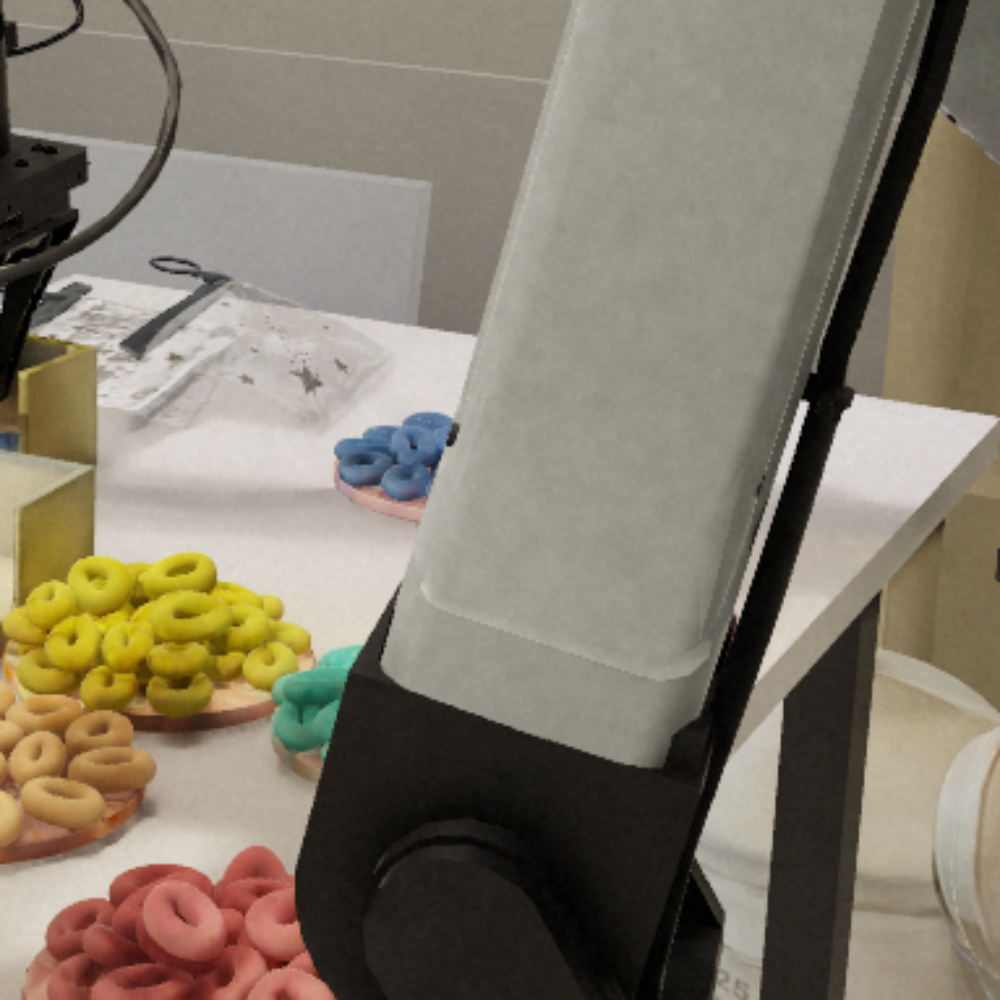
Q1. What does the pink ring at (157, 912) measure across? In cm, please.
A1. It measures about 1.7 centimetres.

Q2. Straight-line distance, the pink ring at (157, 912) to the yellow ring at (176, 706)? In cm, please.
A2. Roughly 17.9 centimetres in a straight line.

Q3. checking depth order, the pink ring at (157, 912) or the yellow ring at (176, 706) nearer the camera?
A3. The pink ring sits closer.

